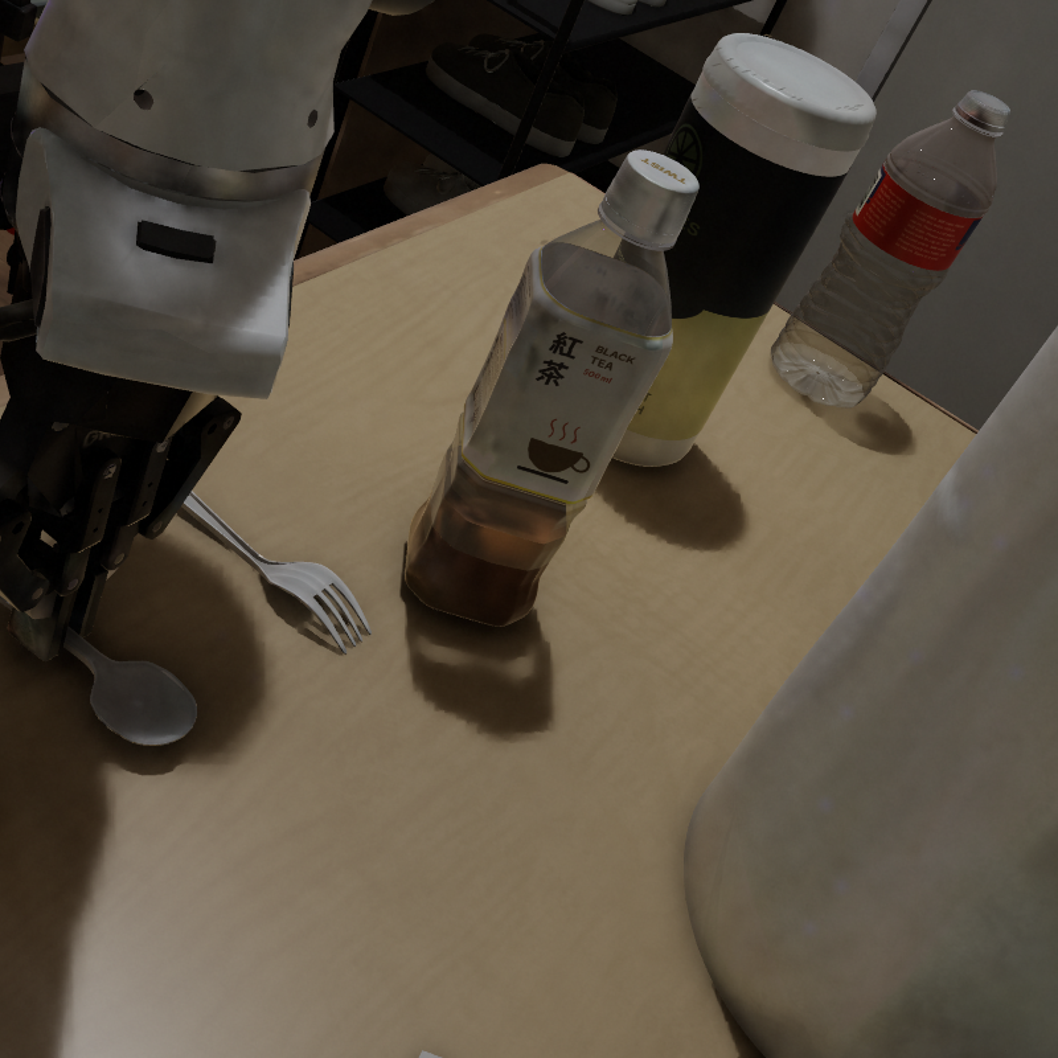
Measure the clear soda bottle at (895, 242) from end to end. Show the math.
True span ≈ 18.4 cm
Edges: (800, 393), (971, 123)
Apparent span = √((971 − 800)² + (393 − 123)²) = 320 px
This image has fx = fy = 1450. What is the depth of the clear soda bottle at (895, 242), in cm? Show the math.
Distance from the camera = focal length × true span / apparent span = 1450 × 18.4 / 320 = 83.4 cm
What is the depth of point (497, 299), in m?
0.877
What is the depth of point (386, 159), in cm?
230.6
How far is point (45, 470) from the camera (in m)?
0.461
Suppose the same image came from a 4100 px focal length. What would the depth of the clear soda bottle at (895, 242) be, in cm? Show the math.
Distance from the camera = focal length × true span / apparent span = 4100 × 18.4 / 320 = 235.8 cm
